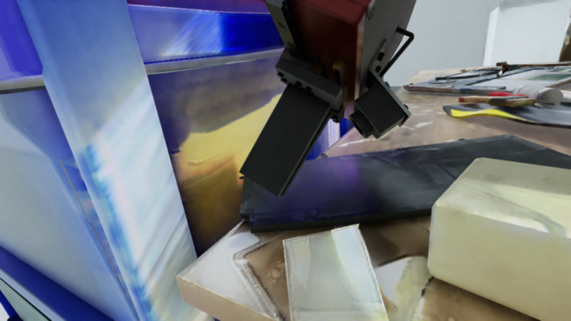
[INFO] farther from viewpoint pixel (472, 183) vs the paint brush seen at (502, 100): the paint brush seen at (502, 100)
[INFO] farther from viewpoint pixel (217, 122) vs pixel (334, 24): pixel (217, 122)
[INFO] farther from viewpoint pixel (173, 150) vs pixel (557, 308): pixel (173, 150)
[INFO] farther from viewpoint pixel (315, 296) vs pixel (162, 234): pixel (162, 234)
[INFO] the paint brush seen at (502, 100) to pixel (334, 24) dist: 31.7 cm
